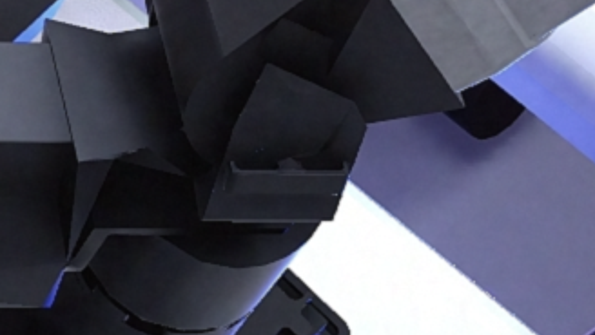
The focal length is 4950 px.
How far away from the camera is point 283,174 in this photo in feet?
4.082

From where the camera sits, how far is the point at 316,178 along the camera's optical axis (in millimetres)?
1248

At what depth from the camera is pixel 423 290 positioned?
1627mm

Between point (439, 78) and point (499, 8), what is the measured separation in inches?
1.01

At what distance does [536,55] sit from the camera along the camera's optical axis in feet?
5.581

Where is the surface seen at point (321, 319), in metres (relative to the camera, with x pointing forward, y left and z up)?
(1.409, -0.007, -0.043)

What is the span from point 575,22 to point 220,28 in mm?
479

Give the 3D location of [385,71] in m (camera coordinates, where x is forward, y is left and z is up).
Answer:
(1.240, -0.022, 0.024)

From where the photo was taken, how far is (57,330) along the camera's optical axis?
1.361 metres

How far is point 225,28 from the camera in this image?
4.033 feet

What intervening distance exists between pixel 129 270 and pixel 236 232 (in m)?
0.036

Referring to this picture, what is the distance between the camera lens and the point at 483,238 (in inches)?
102.74

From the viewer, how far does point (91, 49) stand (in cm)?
128.3

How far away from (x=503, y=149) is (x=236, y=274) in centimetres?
136.5

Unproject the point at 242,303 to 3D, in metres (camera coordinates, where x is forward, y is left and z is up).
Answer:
(1.316, 0.015, -0.036)

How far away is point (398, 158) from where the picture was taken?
2645mm
